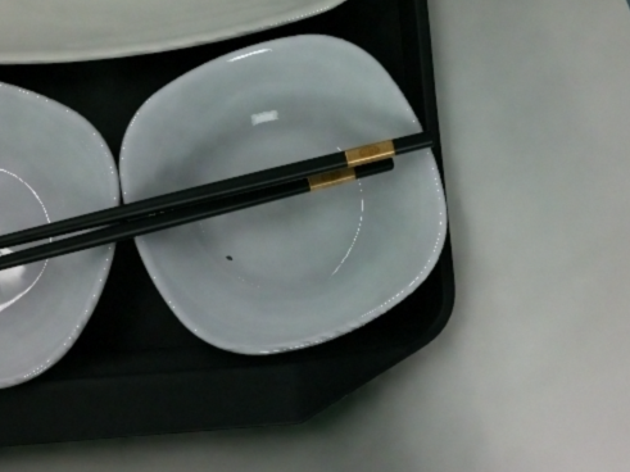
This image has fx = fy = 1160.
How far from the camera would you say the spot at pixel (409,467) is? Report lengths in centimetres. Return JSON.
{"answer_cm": 49.1}
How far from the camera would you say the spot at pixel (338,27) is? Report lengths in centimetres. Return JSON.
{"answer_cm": 52.0}
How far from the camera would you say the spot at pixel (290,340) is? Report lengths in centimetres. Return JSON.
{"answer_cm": 46.5}
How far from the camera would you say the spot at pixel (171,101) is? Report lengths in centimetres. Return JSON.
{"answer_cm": 48.3}
